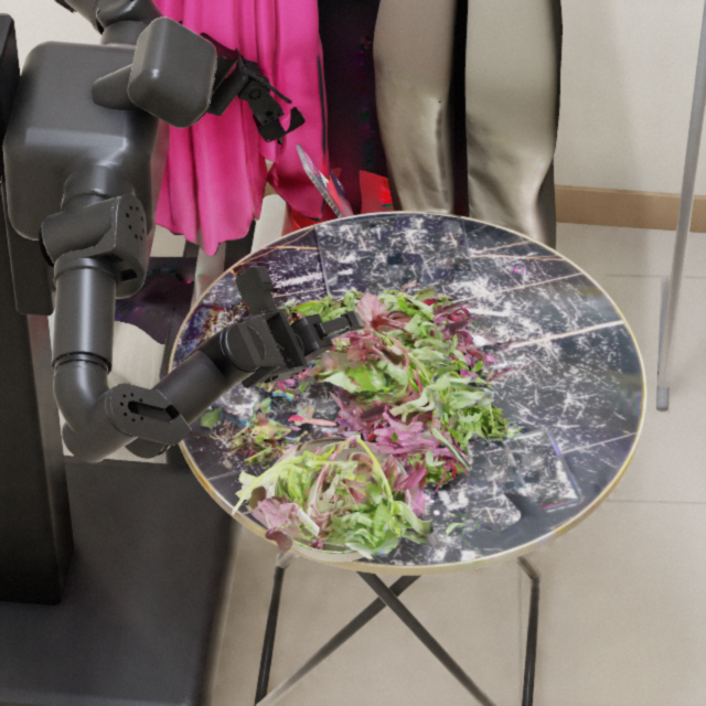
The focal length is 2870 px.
From the viewpoint, the black tablet at x=341, y=207 is farther than the point at x=77, y=376 by approximately 1.08 m.
Measured in 3D, the distance from the point at x=227, y=407 to the point at x=261, y=438 is 0.10 m.
The distance between the lens and the point at x=261, y=438 is 4.60 m.
The distance from the camera to the salad greens at x=349, y=501 comes out to 4.47 m.
From where the picture was taken, the point at x=613, y=344 is about 4.76 m away.
